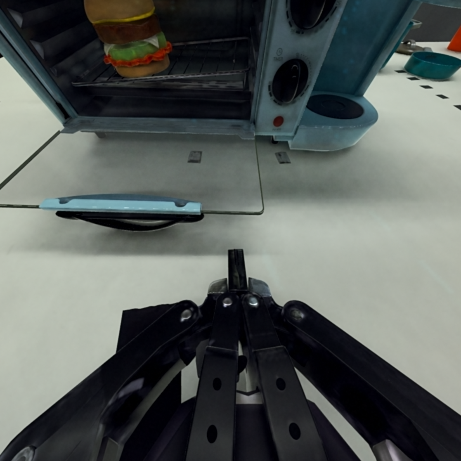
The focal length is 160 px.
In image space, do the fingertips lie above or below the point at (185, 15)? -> The fingertips appear below the point at (185, 15) in the picture.
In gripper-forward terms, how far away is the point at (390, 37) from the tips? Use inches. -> Approximately 8.0 in.
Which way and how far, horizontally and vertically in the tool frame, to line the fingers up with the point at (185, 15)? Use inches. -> The gripper should go 2.6 in to the left and 9.5 in up.
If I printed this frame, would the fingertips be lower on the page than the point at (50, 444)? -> No.
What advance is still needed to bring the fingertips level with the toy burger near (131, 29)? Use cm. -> 13.3 cm forward.
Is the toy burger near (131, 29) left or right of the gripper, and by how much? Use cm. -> 10.2 cm to the left, roughly.
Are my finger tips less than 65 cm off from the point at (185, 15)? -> yes
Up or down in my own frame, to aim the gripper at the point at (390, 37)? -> To aim directly at the point at (390, 37), the end effector must shift, in its own frame, up.
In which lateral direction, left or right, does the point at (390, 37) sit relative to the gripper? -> Should be right.
